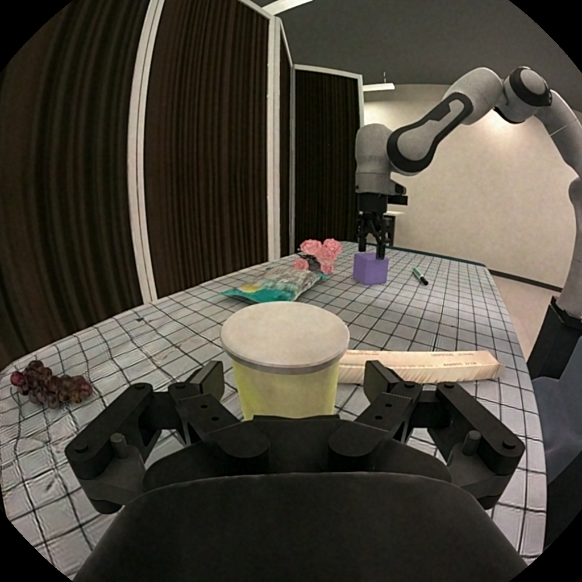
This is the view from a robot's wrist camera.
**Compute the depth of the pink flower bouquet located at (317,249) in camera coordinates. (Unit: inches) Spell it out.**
Twenty-six inches.

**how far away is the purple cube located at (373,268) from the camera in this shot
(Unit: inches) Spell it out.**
Twenty-four inches.

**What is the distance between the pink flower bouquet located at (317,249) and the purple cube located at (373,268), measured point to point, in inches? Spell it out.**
Six inches.

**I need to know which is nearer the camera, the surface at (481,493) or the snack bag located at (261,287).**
The surface at (481,493).

